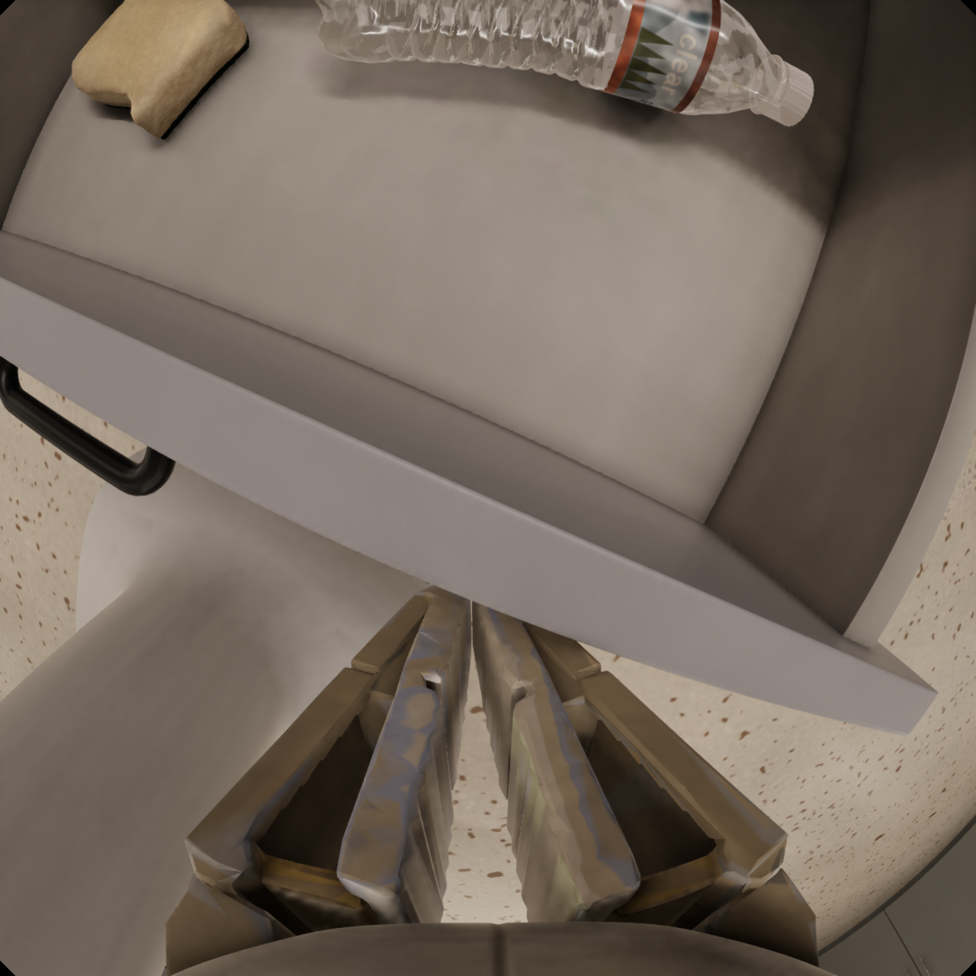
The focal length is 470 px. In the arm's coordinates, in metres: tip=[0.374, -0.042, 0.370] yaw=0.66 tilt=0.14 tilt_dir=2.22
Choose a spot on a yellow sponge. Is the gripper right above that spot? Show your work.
Yellow sponge: pixel (159, 78)
Spot straight below the gripper: (483, 426)
Offset right in the image ≈ -0.149 m
Offset up in the image ≈ 0.217 m
Image right, in the arm's axes = (cos(yaw), sin(yaw)) = (cos(0.66), sin(0.66)) = (0.790, 0.613)
Image up, in the arm's axes = (-sin(yaw), cos(yaw)) = (-0.613, 0.790)
Move = offset right × image right + offset up × image up = -0.149 × (0.790, 0.613) + 0.217 × (-0.613, 0.790) = (-0.251, 0.080) m
Target = tip + move = (0.374, -0.042) + (-0.251, 0.080) = (0.123, 0.038) m
Length of the move = √((-0.251)² + 0.080²) = 0.263 m
Lined up (within 0.02 m)? 0.263 ≥ 0.02, so no
